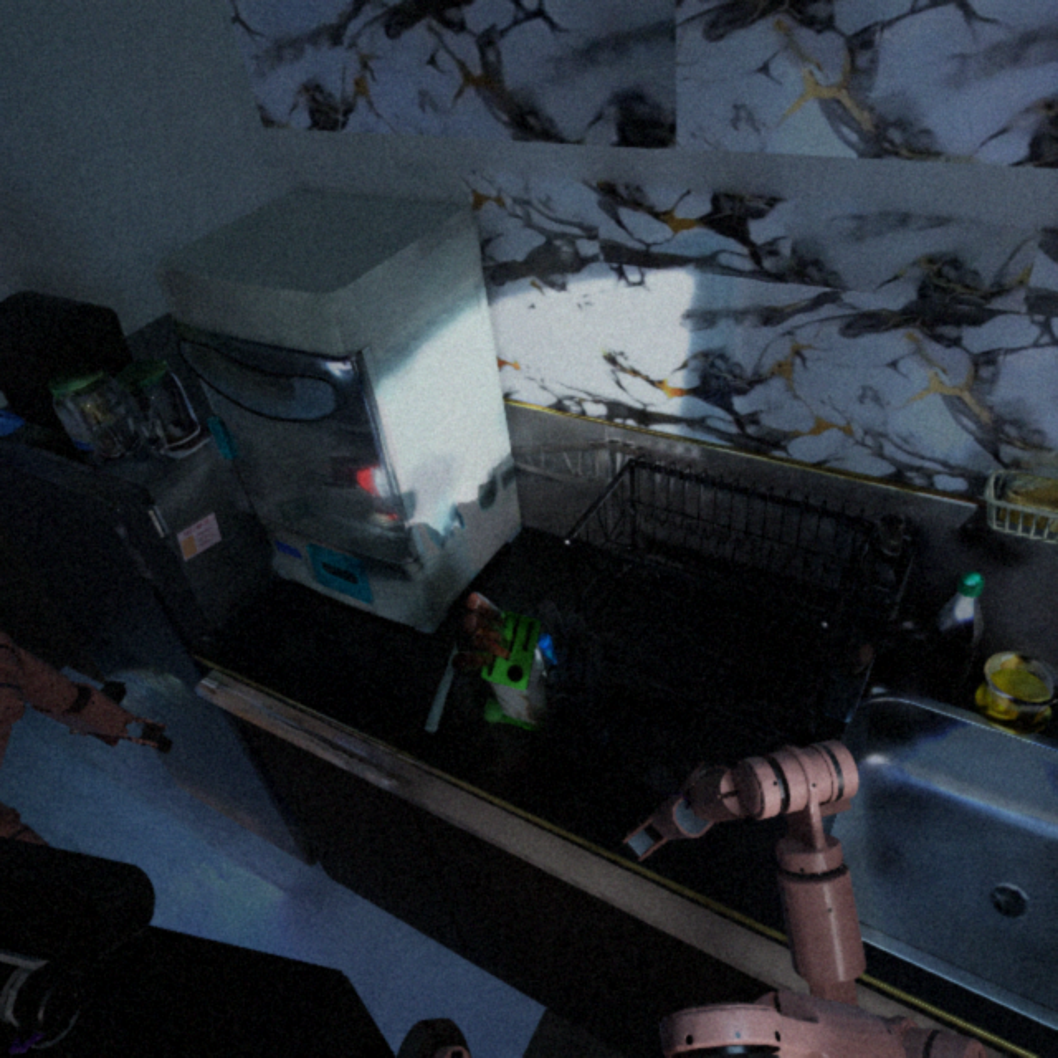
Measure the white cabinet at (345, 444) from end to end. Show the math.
True size: about 74.5 cm
Endpoints: (306, 188), (372, 613)
Size in pixels = sqrt((372 - 306)^2 + (613 - 188)^2) = 430 px
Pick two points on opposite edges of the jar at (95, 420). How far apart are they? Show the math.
True size: about 17.7 cm
Endpoints: (74, 365), (112, 462)
Size in pixels = sqrt((112 - 74)^2 + (462 - 365)^2) = 104 px
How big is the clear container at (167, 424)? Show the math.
True size: about 16.4 cm
Endpoints: (136, 362), (179, 449)
Size in pixels = sqrt((179 - 136)^2 + (449 - 362)^2) = 97 px
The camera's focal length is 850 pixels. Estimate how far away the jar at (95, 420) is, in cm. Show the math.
Distance from the camera = focal length * true size / size in pixels = 850 * 17.7 / 104 = 144.7 cm
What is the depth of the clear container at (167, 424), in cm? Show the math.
Distance from the camera = focal length * true size / size in pixels = 850 * 16.4 / 97 = 143.7 cm
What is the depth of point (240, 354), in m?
1.286
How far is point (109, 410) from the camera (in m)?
1.454
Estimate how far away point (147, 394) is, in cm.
143.4
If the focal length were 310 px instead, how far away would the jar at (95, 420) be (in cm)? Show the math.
Distance from the camera = focal length * true size / size in pixels = 310 * 17.7 / 104 = 52.8 cm
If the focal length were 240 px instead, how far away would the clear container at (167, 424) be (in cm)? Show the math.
Distance from the camera = focal length * true size / size in pixels = 240 * 16.4 / 97 = 40.6 cm
